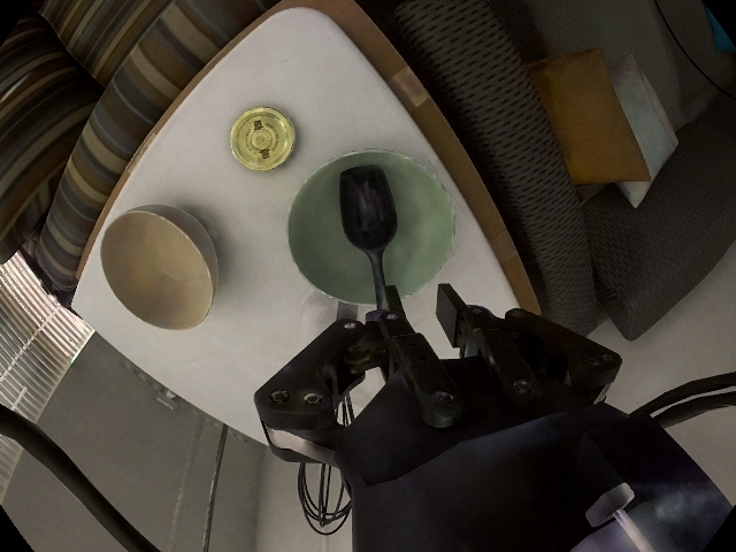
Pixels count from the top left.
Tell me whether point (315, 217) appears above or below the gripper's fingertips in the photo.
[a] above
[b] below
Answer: a
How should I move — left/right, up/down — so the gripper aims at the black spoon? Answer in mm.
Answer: left 15mm and up 18mm
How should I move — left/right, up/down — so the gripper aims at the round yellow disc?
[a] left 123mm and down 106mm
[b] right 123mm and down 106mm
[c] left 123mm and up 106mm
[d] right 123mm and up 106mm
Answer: c
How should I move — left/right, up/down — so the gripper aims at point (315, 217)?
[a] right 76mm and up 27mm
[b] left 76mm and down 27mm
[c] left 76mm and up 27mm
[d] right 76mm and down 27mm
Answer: c
